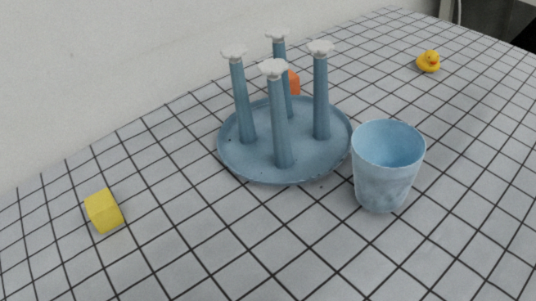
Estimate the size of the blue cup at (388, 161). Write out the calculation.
Real size ≈ 10.0 cm
Endpoints: (388, 118), (388, 212)
Apparent size = 212 − 118 = 94 px
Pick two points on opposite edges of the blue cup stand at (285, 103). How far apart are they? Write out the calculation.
Real size ≈ 19.2 cm
Endpoints: (282, 186), (289, 28)
Apparent size = √((289 − 282)² + (186 − 28)²) = 158 px
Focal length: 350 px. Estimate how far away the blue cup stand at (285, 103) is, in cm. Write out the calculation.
Depth = focal length × real size / apparent size = 350 × 19.2 / 158 = 42.5 cm
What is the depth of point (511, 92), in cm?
55.2
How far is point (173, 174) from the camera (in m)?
0.425
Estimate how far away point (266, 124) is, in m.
0.493
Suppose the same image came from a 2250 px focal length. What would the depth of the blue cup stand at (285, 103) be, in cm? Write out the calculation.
Depth = focal length × real size / apparent size = 2250 × 19.2 / 158 = 273.4 cm
